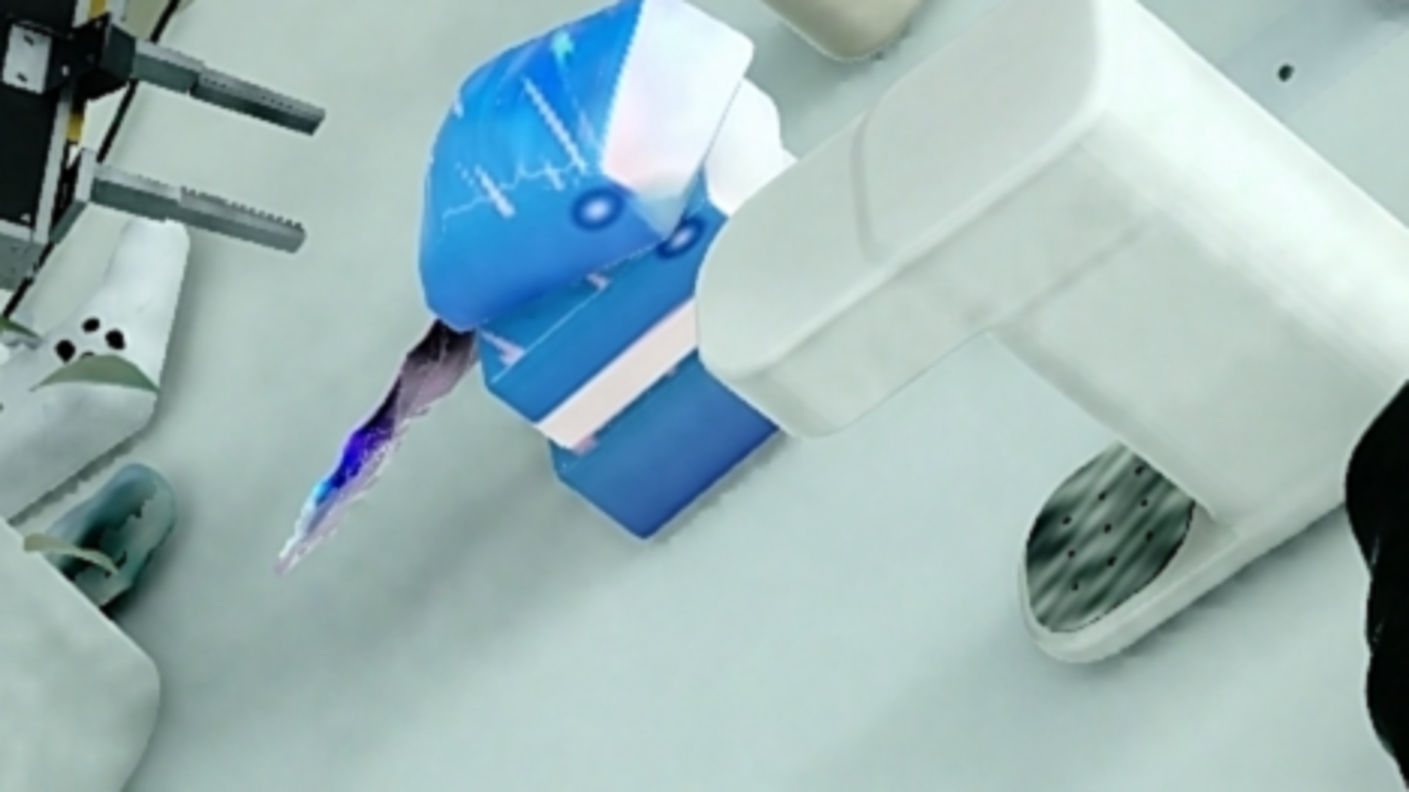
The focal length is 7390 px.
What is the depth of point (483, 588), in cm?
309.7
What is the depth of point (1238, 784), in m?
2.65
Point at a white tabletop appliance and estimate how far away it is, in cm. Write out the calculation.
Pixel: (1016, 218)
Endpoints: (848, 123), (1316, 517)
Apparent size = √((1316 − 848)² + (517 − 123)²) = 612 px
Physical size ≈ 22.4 cm
Depth = focal length × physical size / apparent size = 7390 × 22.4 / 612 = 270.5 cm
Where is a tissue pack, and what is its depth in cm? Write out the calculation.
Pixel: (558, 206)
Endpoints: (421, 219), (743, 75)
Apparent size = √((743 − 421)² + (219 − 75)²) = 353 px
Physical size ≈ 14.1 cm
Depth = focal length × physical size / apparent size = 7390 × 14.1 / 353 = 295.2 cm
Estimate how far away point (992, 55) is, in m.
2.64
